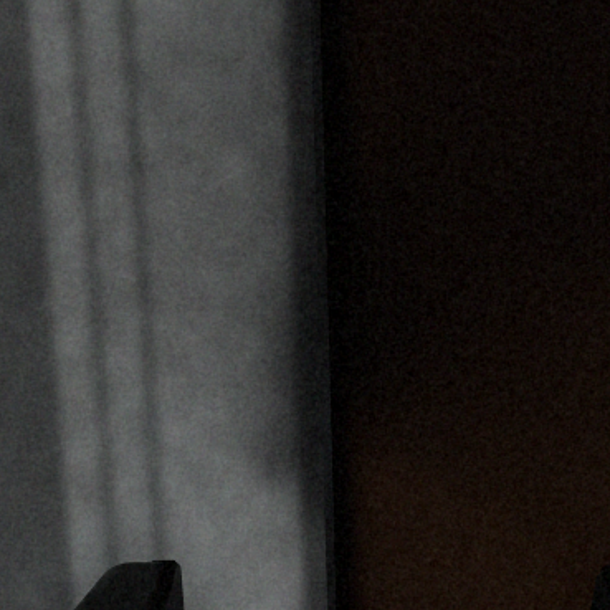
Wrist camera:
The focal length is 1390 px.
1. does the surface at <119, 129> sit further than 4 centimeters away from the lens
yes
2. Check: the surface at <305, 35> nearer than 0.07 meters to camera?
no
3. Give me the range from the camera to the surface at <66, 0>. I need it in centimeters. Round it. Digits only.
10
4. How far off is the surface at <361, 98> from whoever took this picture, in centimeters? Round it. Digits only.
11
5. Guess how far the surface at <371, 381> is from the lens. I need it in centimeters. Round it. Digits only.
12
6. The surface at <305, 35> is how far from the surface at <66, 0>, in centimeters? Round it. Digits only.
2
